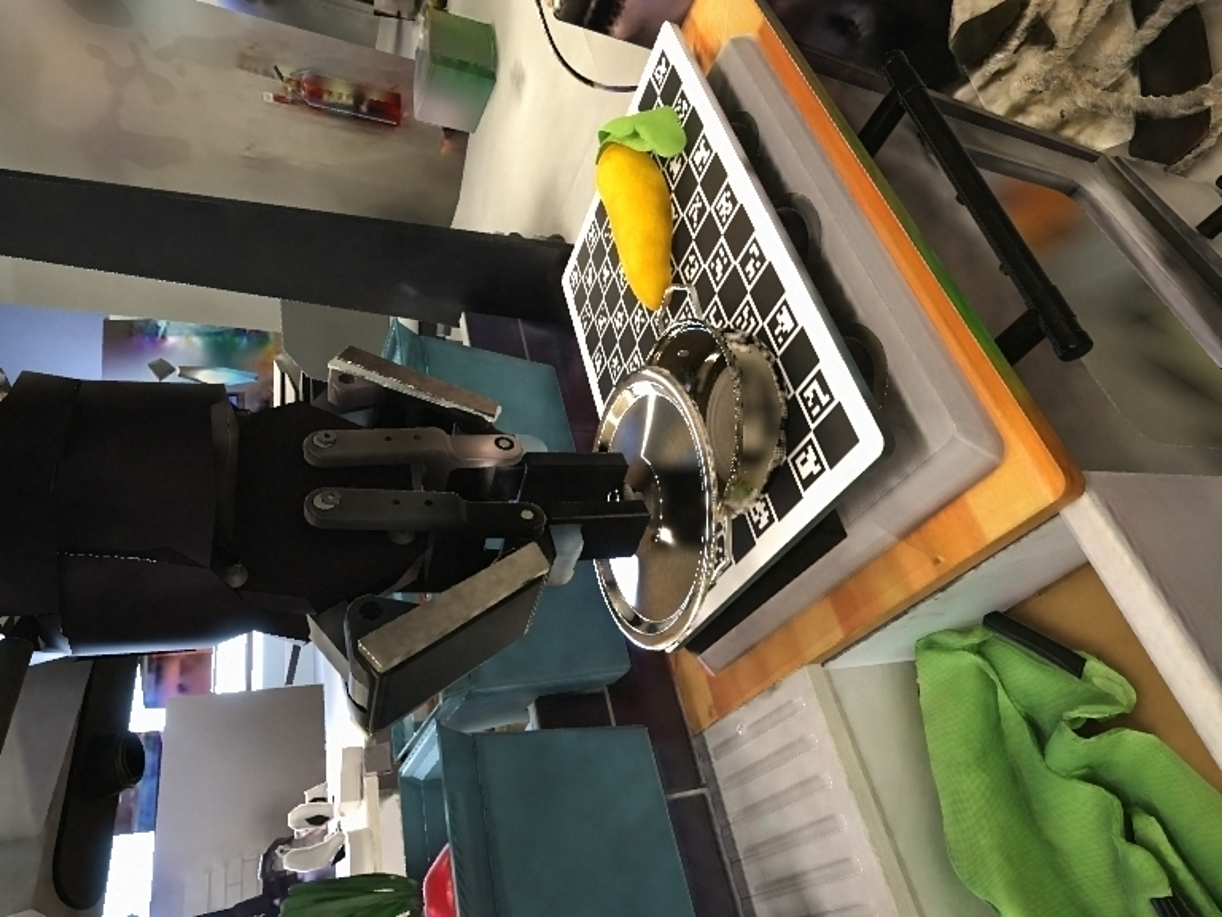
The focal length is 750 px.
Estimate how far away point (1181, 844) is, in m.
0.299
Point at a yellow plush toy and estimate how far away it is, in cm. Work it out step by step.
Position in the image: (618, 175)
Edges: (627, 281), (645, 111)
Size in the image = sqrt((645 - 627)^2 + (281 - 111)^2) = 171 px
Physical size: about 9.5 cm
Distance = focal length * physical size / size in the image = 750 * 9.5 / 171 = 41.7 cm
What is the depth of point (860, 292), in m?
0.331
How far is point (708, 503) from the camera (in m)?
0.225
